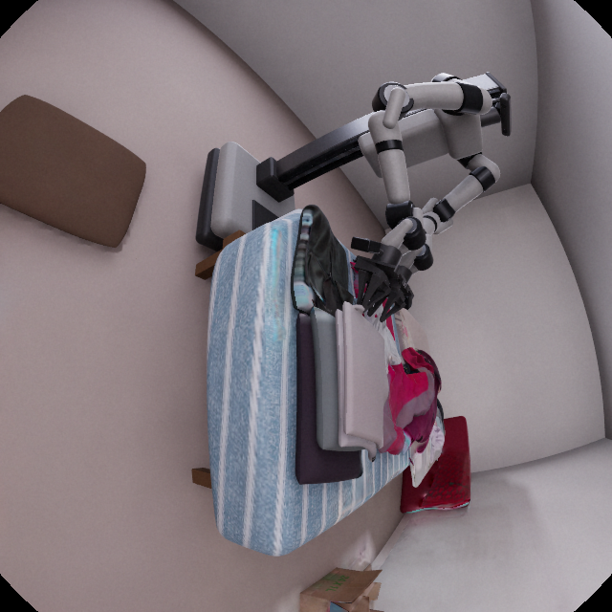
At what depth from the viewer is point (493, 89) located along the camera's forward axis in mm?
598

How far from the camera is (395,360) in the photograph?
100.0 centimetres

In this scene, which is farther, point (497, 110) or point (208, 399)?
point (497, 110)

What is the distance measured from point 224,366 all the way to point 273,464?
0.21 m

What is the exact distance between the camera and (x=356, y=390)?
1.500 feet

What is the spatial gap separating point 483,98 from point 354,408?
31.05 inches

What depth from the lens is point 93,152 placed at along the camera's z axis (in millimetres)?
590

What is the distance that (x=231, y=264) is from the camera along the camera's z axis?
605 mm

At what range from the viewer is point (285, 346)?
52.9 centimetres

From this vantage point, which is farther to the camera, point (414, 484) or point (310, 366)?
point (414, 484)

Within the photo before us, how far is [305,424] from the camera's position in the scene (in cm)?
46.6

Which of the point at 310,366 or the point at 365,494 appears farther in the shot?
the point at 365,494

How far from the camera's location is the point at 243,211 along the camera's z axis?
934mm

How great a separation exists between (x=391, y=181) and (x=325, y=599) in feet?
5.24

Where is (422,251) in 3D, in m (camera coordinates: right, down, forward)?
(0.283, -0.134, 0.634)

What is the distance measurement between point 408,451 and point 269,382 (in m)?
0.97

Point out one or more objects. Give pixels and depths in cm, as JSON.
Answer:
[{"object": "light grey folded garment", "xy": [370, 447], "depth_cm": 50.1}, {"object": "dark folded garment", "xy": [341, 469], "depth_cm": 47.4}]

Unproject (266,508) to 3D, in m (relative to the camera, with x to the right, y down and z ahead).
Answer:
(-0.069, 0.350, 0.395)
